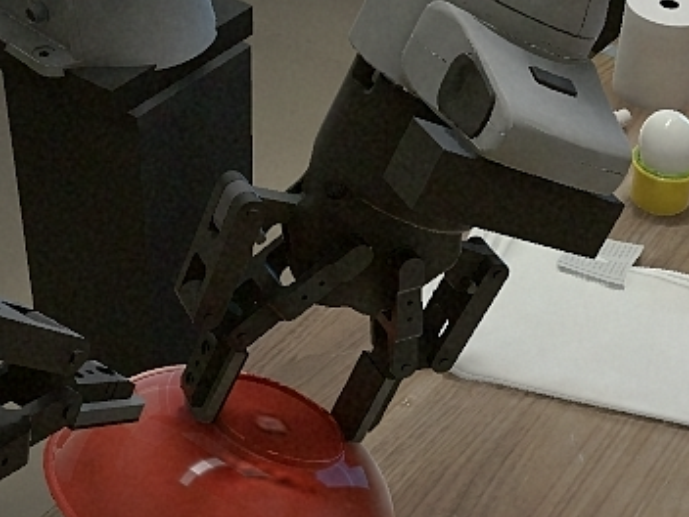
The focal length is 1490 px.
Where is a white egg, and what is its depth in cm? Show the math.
Position in the image: (672, 149)
Endpoints: (668, 110), (668, 173)
Apparent span = 173 - 110 = 63 px
Physical span ≈ 4.6 cm
Depth = focal length × physical span / apparent span = 1490 × 4.6 / 63 = 108.8 cm
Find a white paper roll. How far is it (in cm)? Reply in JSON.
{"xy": [652, 71], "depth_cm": 120.7}
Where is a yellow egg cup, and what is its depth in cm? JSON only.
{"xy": [646, 188], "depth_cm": 110.6}
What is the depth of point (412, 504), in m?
0.872
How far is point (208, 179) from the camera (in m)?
1.265
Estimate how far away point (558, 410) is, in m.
0.947
